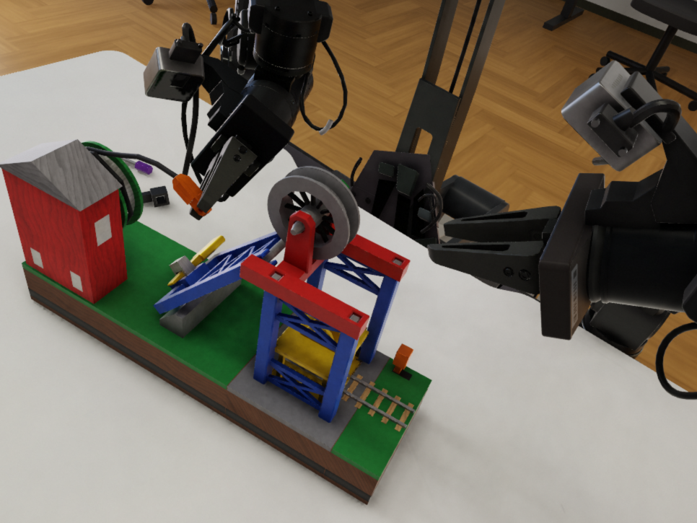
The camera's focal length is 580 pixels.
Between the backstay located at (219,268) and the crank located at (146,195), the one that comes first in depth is the backstay.
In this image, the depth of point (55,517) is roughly 44.2 cm.
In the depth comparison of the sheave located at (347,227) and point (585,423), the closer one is the sheave located at (347,227).
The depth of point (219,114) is 51.4 cm.
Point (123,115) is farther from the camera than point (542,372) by 21.9 cm.
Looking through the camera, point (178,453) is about 49.6 cm away.
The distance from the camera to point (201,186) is 50.3 cm.
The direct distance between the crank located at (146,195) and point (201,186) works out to 24.5 cm.
